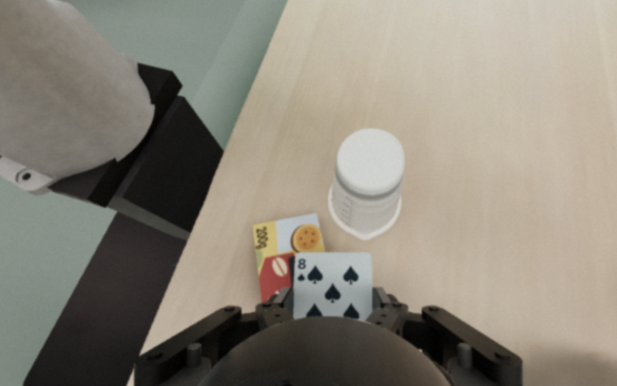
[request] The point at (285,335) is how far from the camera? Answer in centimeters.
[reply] 6.1 centimeters, roughly.
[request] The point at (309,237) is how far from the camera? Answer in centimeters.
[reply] 25.1 centimeters, roughly.
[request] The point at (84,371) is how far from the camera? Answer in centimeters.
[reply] 78.0 centimeters, roughly.
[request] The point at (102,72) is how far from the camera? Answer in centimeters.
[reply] 28.7 centimeters, roughly.
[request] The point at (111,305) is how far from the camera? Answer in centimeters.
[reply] 84.2 centimeters, roughly.
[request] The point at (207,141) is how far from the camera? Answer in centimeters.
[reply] 43.3 centimeters, roughly.
